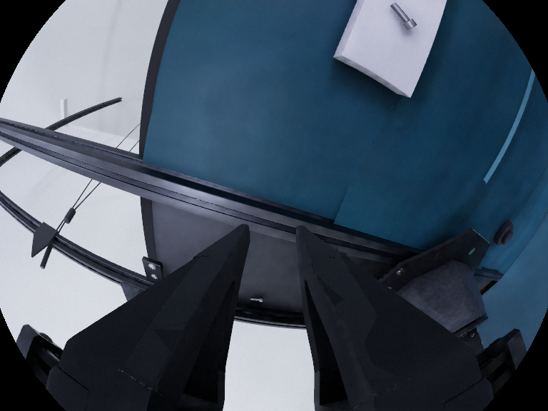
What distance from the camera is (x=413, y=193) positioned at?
0.442ft

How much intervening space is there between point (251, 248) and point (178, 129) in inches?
4.43

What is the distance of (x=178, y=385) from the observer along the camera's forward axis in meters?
0.02

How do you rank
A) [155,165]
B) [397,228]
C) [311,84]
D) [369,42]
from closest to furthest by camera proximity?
[369,42] < [311,84] < [155,165] < [397,228]

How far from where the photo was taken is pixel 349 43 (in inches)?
2.64

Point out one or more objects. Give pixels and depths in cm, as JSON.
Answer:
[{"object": "screw", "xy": [407, 23], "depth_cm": 5.2}]

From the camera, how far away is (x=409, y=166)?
0.12 metres

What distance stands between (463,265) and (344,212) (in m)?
0.18

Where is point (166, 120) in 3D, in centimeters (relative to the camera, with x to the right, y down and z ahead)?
(-6.6, -5.2, 10.4)

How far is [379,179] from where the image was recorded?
0.421ft

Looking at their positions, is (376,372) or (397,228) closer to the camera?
(376,372)

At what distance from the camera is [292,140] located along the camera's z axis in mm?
114

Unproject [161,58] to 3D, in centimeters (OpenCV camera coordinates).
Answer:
(-6.4, -8.4, 8.1)

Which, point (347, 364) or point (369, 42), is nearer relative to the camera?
point (347, 364)

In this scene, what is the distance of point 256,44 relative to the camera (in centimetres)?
8.1

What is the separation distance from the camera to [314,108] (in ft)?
0.34

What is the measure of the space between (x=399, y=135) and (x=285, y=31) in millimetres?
94

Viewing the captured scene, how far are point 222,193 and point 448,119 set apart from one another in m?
0.17
